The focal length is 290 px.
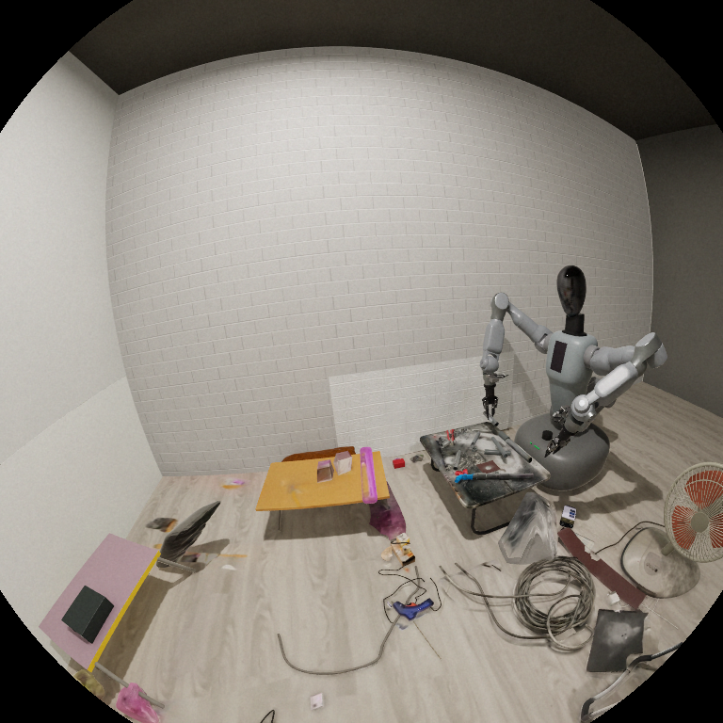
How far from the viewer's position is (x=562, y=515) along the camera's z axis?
108.4 centimetres

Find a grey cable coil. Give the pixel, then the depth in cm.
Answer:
[522, 586], 77.7 cm

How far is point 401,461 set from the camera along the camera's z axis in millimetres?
1718

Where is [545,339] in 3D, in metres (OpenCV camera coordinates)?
(0.985, -0.118, 1.363)

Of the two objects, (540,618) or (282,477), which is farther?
(282,477)

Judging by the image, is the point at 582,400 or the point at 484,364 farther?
the point at 484,364

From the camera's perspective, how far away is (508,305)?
1481mm

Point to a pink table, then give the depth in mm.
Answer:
(112, 569), 636 mm

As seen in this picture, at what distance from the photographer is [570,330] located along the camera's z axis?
3.915ft

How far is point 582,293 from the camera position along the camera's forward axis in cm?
108.4

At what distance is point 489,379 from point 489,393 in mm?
80

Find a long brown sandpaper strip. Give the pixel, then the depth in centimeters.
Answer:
(608, 572), 68.8 centimeters

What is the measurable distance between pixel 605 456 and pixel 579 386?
0.475m

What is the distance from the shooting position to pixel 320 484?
49.37 inches

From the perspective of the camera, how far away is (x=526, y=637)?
1.869ft

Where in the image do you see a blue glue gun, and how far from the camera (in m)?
(409, 613), 0.777 m

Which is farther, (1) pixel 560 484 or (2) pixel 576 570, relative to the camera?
(1) pixel 560 484

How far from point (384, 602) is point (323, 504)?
1.594 feet

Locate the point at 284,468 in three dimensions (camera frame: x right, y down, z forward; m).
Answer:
(-0.387, 0.538, 1.385)

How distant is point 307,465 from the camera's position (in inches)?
55.24

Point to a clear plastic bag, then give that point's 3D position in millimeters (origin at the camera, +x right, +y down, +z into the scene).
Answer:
(540, 542), at (730, 738, 884)

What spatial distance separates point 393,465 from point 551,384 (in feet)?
3.360
